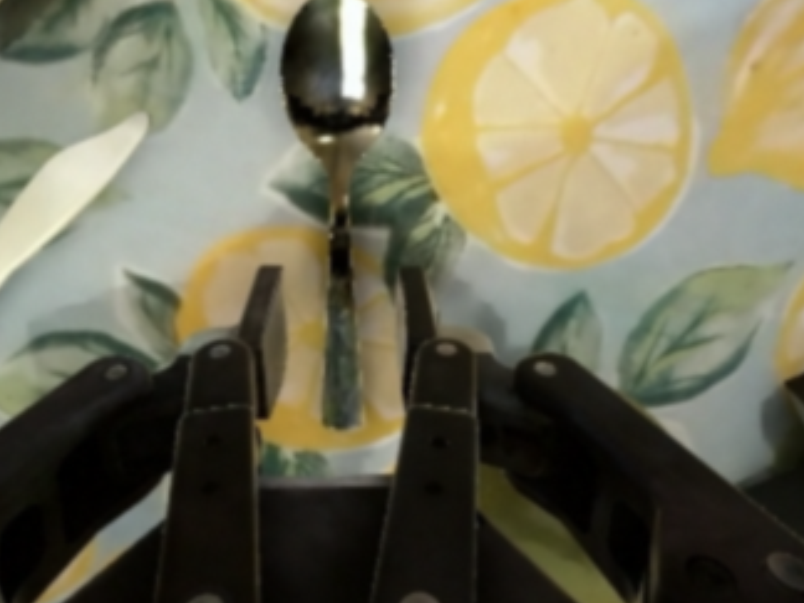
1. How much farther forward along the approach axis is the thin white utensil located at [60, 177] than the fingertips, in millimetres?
Around 14 millimetres.
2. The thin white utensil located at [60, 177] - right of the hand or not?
No.
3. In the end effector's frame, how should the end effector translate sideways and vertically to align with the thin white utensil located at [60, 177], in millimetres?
Left: 78 millimetres, up: 30 millimetres.
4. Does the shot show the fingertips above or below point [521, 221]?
Below.
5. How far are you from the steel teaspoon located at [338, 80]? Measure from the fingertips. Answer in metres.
Around 0.059 metres.
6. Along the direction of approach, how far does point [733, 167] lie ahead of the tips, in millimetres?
Around 17 millimetres.
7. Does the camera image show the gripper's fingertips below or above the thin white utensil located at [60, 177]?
Below.
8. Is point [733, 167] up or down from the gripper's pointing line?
Up.
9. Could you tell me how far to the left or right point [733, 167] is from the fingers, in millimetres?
Right: 109 millimetres.
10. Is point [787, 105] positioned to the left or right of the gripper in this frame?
Right.
